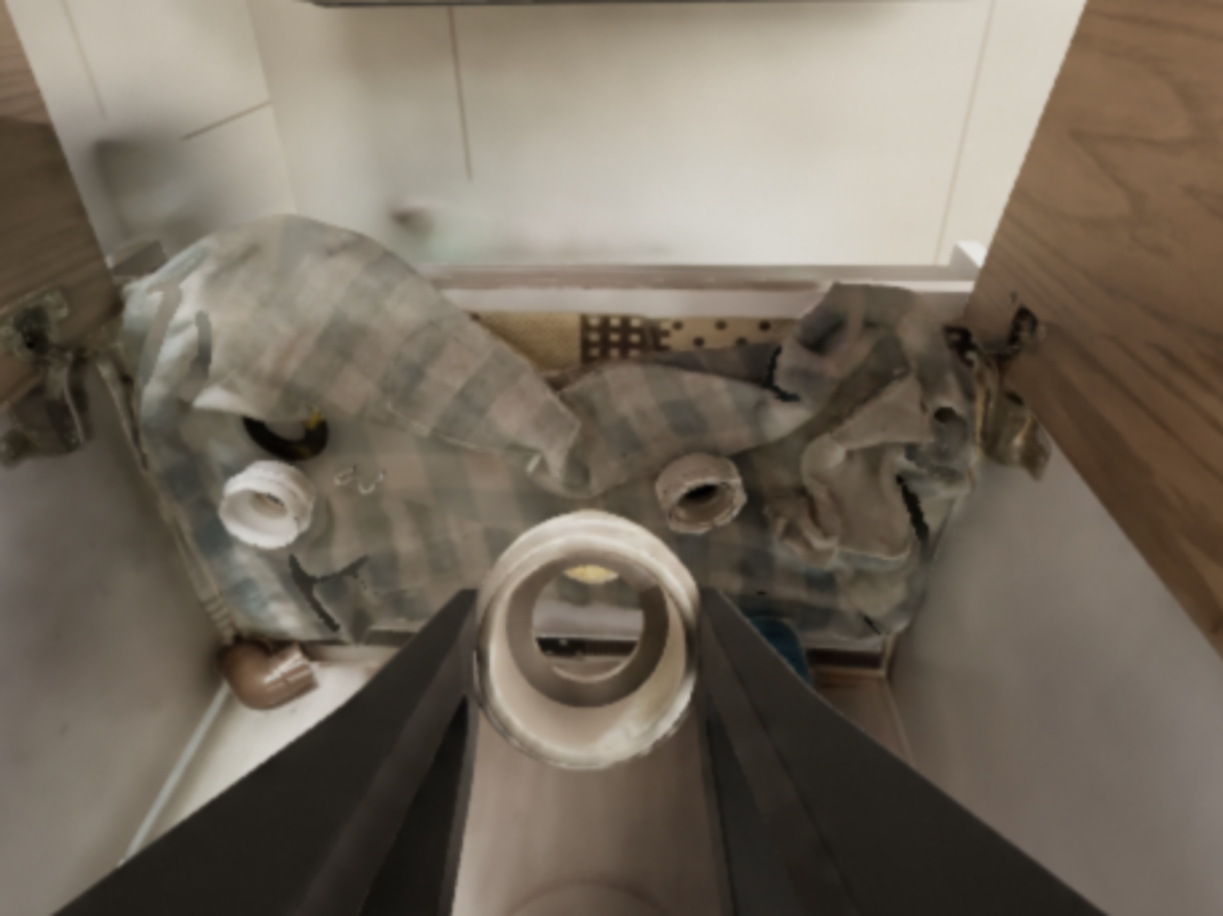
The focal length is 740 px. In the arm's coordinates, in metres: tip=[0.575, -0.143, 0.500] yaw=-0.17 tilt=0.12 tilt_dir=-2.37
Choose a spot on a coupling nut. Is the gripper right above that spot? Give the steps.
Coupling nut: pixel (707, 472)
Where the gripper would land: (646, 63)
Offset right in the picture ≈ 0.044 m
Offset up in the picture ≈ -0.160 m
Picture right, in the arm's axes = (cos(yaw), sin(yaw)) = (cos(-0.17), sin(-0.17)) = (0.986, -0.169)
Picture up, in the arm's axes = (-sin(yaw), cos(yaw)) = (0.169, 0.986)
Move = offset right × picture right + offset up × picture up = 0.044 × (0.986, -0.169) + (-0.160) × (0.169, 0.986) = (0.016, -0.165) m
Target = tip + move = (0.575, -0.143) + (0.016, -0.165) = (0.591, -0.308) m
Length of the move = √(0.016² + (-0.165)²) = 0.166 m
Lined up (within 0.02 m)? 0.166 ≥ 0.02, so no
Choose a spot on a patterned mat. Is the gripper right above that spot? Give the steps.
Patterned mat: pixel (541, 336)
Where the gripper would land: (646, 63)
Offset right in the picture ≈ -0.050 m
Offset up in the picture ≈ -0.100 m
Picture right, in the arm's axes = (cos(yaw), sin(yaw)) = (cos(-0.17), sin(-0.17)) = (0.986, -0.169)
Picture up, in the arm's axes = (-sin(yaw), cos(yaw)) = (0.169, 0.986)
Move = offset right × picture right + offset up × picture up = -0.050 × (0.986, -0.169) + (-0.100) × (0.169, 0.986) = (-0.066, -0.090) m
Target = tip + move = (0.575, -0.143) + (-0.066, -0.090) = (0.509, -0.233) m
Length of the move = √((-0.066)² + (-0.090)²) = 0.112 m
Lined up (within 0.02 m)? 0.112 ≥ 0.02, so no
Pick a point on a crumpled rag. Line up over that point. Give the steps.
Crumpled rag: pixel (833, 515)
Where the gripper would land: (646, 63)
Offset right in the picture ≈ 0.123 m
Offset up in the picture ≈ -0.204 m
Picture right, in the arm's axes = (cos(yaw), sin(yaw)) = (cos(-0.17), sin(-0.17)) = (0.986, -0.169)
Picture up, in the arm's axes = (-sin(yaw), cos(yaw)) = (0.169, 0.986)
Move = offset right × picture right + offset up × picture up = 0.123 × (0.986, -0.169) + (-0.204) × (0.169, 0.986) = (0.087, -0.222) m
Target = tip + move = (0.575, -0.143) + (0.087, -0.222) = (0.662, -0.365) m
Length of the move = √(0.087² + (-0.222)²) = 0.238 m
Lined up before the move (within 0.02 m)? 0.238 ≥ 0.02, so no
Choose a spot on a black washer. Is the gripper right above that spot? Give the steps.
Black washer: pixel (319, 427)
Where the gripper would land: (646, 63)
Offset right in the picture ≈ -0.178 m
Offset up in the picture ≈ -0.153 m
Picture right, in the arm's axes = (cos(yaw), sin(yaw)) = (cos(-0.17), sin(-0.17)) = (0.986, -0.169)
Picture up, in the arm's axes = (-sin(yaw), cos(yaw)) = (0.169, 0.986)
Move = offset right × picture right + offset up × picture up = -0.178 × (0.986, -0.169) + (-0.153) × (0.169, 0.986) = (-0.201, -0.121) m
Target = tip + move = (0.575, -0.143) + (-0.201, -0.121) = (0.374, -0.264) m
Length of the move = √((-0.201)² + (-0.121)²) = 0.235 m
Lined up (within 0.02 m)? 0.235 ≥ 0.02, so no
